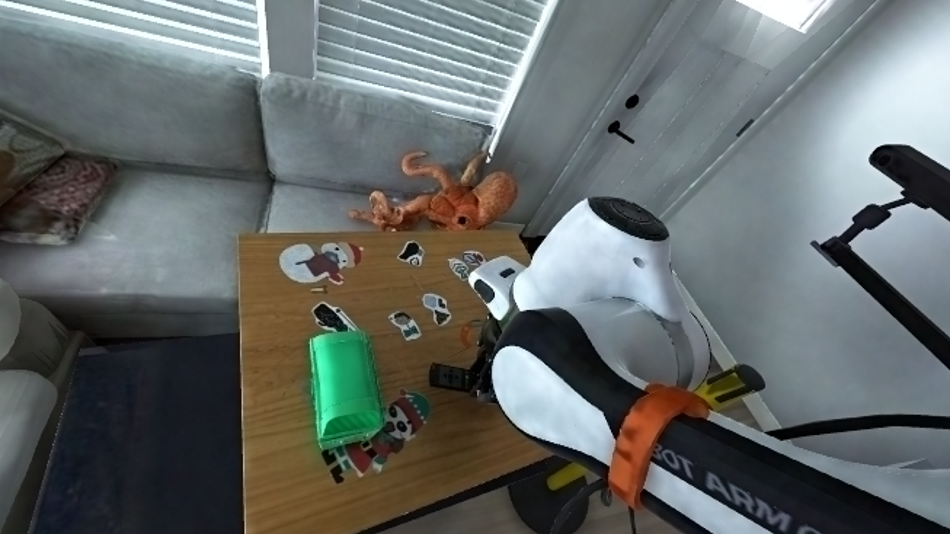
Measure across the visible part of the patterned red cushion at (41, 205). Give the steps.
True span ≈ 20.3 cm
Endpoints: (25, 186), (71, 241)
Apparent span = √((71 - 25)² + (241 - 186)²) = 72 px
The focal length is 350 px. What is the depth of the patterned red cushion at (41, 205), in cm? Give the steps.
Depth = focal length × true span / apparent span = 350 × 20.3 / 72 = 98.7 cm
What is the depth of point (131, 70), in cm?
110.8
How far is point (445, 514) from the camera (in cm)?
126.9
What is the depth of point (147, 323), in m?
1.178
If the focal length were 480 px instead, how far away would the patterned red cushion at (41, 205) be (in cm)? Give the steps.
Depth = focal length × true span / apparent span = 480 × 20.3 / 72 = 135.3 cm
